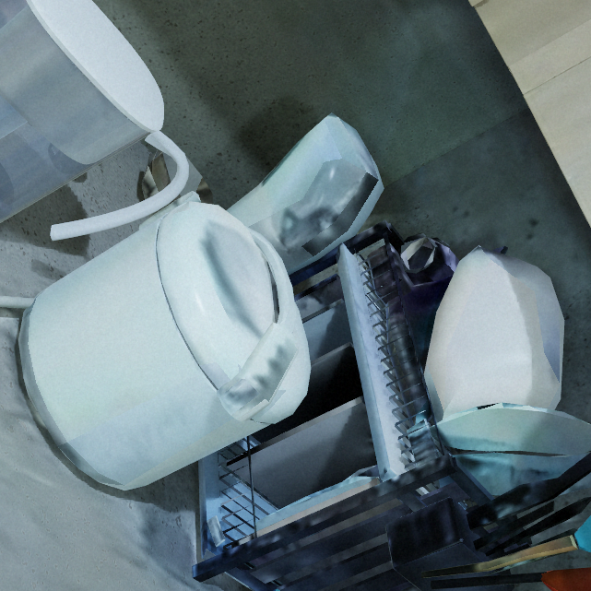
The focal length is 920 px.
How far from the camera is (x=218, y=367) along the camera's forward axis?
90.0 cm

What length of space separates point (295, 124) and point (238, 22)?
0.705 feet

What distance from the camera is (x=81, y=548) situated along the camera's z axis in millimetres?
946

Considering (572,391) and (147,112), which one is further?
(572,391)

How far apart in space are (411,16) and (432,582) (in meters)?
0.863

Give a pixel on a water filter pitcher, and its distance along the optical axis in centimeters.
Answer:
[5, 133], 92.3 centimeters

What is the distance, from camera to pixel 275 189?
4.111 feet

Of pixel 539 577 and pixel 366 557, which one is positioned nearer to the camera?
pixel 539 577

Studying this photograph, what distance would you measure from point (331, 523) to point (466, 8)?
84.5 centimetres

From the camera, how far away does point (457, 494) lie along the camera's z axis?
103.7 centimetres

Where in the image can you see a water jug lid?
(107, 60)

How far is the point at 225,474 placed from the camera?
1.173m

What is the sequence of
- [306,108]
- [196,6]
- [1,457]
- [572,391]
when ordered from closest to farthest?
[1,457]
[572,391]
[196,6]
[306,108]

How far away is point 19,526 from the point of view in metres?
0.882

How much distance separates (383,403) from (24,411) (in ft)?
1.345

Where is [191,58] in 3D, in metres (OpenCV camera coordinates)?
(-0.165, -0.376, 1.456)

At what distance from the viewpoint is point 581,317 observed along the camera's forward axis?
1282mm

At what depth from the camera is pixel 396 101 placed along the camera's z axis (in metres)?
1.554

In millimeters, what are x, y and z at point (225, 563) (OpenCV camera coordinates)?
(-82, 313, 1080)
